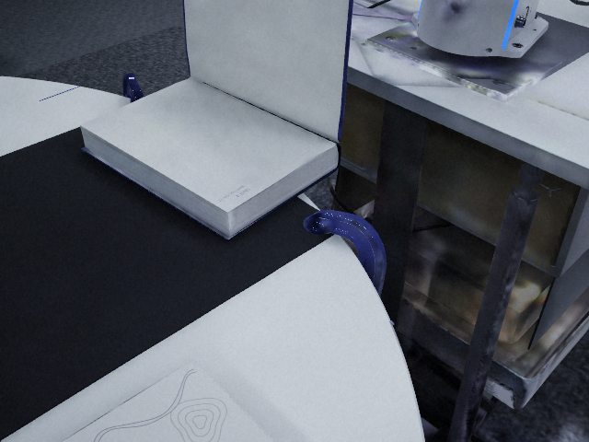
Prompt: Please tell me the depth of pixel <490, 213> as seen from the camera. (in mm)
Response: 1099 millimeters

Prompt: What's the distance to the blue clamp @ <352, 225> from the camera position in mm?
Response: 680 millimeters

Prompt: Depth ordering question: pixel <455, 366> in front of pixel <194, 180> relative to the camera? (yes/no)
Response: no

